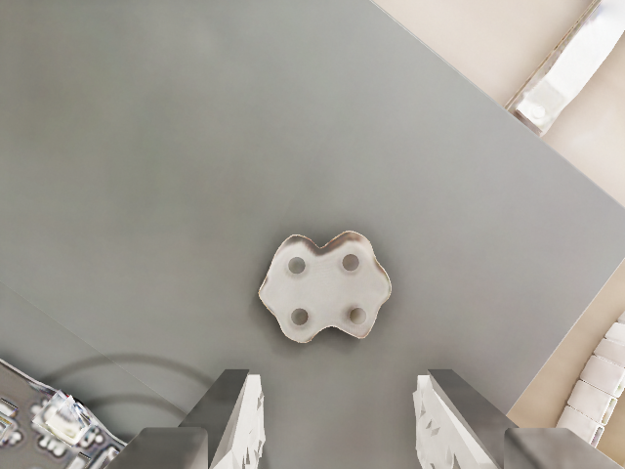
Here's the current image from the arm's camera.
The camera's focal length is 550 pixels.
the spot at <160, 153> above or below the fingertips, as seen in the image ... Above.
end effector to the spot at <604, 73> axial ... 2.8 inches.
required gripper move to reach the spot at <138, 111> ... Left by 1.7 inches, up by 2.3 inches, forward by 0.9 inches.
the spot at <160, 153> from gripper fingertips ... 2.6 inches.
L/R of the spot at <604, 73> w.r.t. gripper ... Right.
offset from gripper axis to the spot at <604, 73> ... Right by 3.3 inches, up by 3.1 inches.
